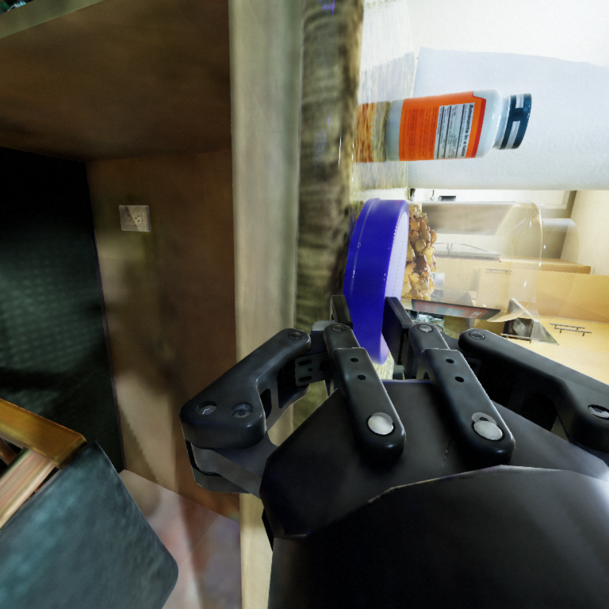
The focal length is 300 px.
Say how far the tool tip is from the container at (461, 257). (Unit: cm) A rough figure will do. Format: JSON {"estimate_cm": 18}
